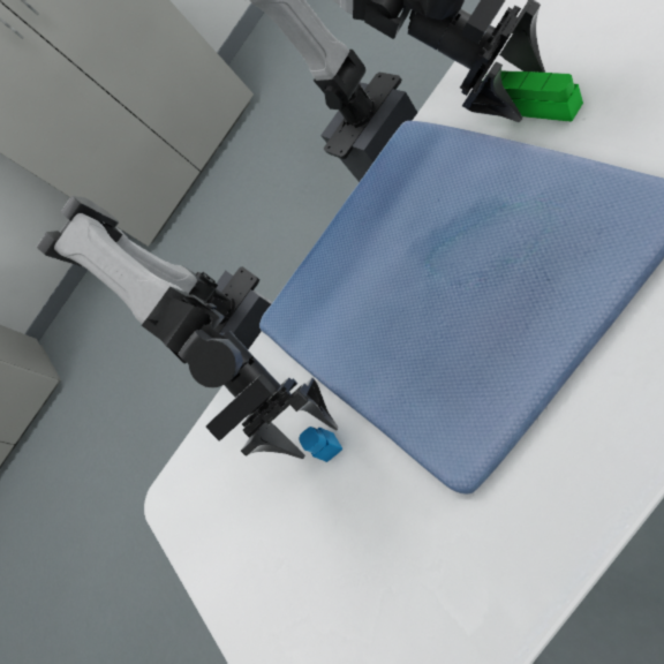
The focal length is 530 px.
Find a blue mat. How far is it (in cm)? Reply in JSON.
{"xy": [405, 272], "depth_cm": 79.0}
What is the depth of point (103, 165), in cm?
230.7
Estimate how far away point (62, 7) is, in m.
1.958
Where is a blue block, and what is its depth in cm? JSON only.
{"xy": [319, 445], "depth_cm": 73.5}
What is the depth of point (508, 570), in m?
0.591
